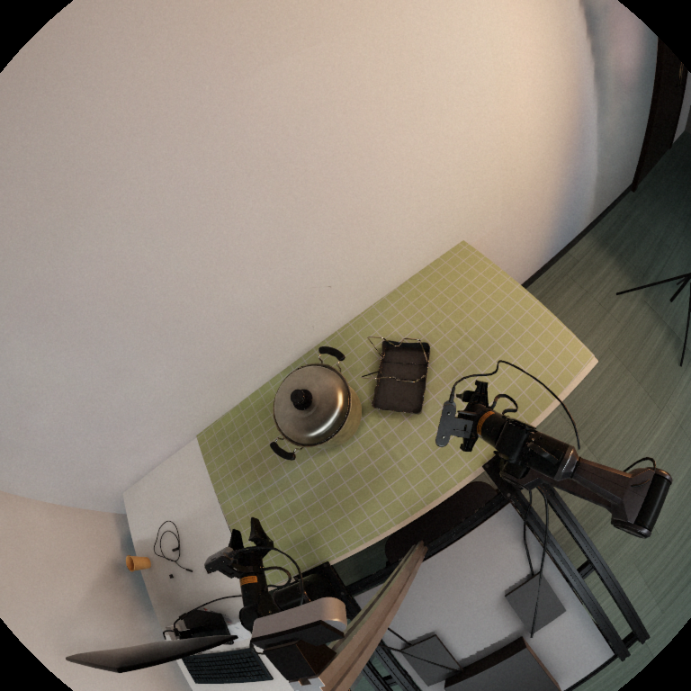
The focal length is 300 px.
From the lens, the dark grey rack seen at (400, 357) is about 34.1 inches away.
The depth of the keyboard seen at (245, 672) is 21.0 inches.
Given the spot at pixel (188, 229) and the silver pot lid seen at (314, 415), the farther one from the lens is the silver pot lid seen at (314, 415).
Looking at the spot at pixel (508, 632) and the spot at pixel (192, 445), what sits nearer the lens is the spot at pixel (508, 632).
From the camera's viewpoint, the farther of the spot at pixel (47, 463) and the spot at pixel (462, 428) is the spot at pixel (47, 463).
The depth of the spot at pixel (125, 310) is 21.5 inches.
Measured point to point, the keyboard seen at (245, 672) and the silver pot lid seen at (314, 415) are 38.0 inches apart.
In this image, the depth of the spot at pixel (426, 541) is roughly 41.8 inches.
